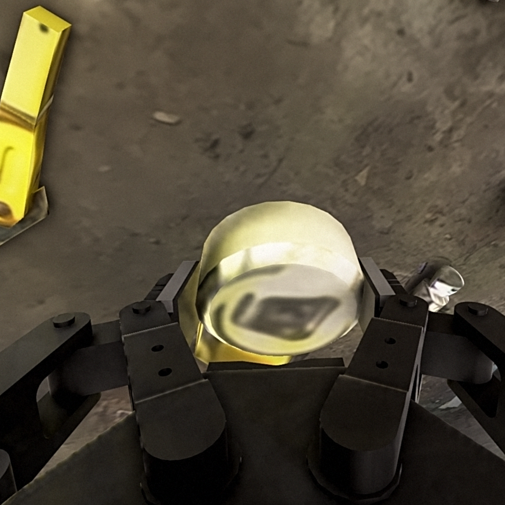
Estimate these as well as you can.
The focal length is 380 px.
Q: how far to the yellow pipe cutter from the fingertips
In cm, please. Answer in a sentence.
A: It's 22.9 centimeters.
